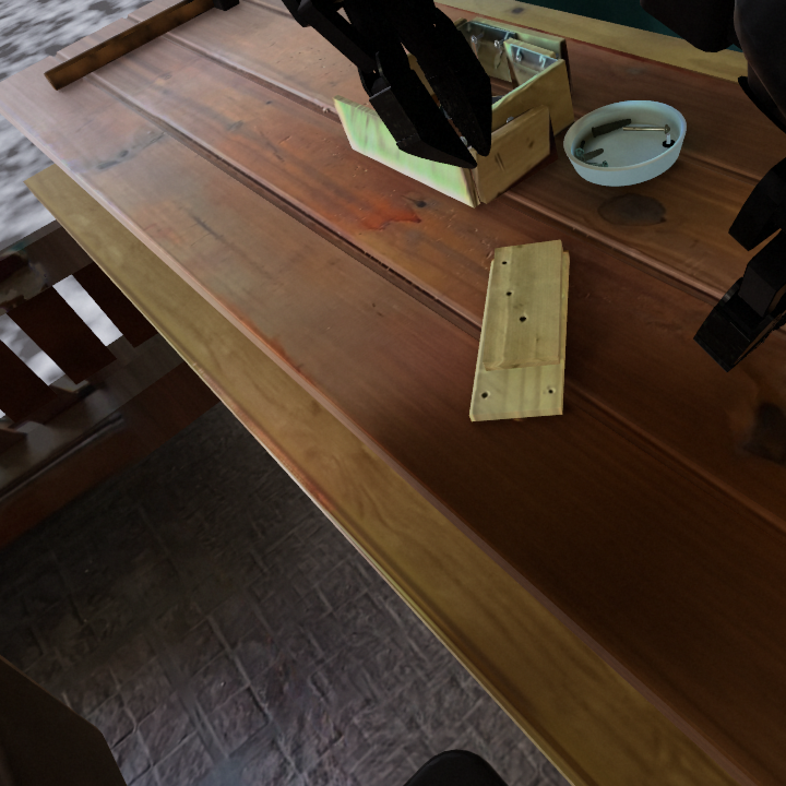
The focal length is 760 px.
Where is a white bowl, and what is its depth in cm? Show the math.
Position in the image: (629, 151)
Edges: (571, 161), (686, 123)
Span in the image = sqrt((686 - 571)^2 + (161 - 123)^2) = 121 px
Actual span ≈ 10.1 cm
Distance = focal length * actual span / span in the image = 760 * 10.1 / 121 = 63.4 cm
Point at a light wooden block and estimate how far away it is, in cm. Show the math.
Position in the image: (531, 301)
Edges: (489, 304), (560, 306)
Span in the image = sqrt((560 - 489)^2 + (306 - 304)^2) = 71 px
Actual span ≈ 5.3 cm
Distance = focal length * actual span / span in the image = 760 * 5.3 / 71 = 56.7 cm
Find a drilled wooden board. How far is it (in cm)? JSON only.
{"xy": [530, 386], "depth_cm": 50.0}
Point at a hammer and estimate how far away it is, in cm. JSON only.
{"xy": [161, 21], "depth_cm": 107.2}
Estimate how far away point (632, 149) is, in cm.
65.4
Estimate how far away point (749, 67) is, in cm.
18.6
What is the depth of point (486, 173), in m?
0.63
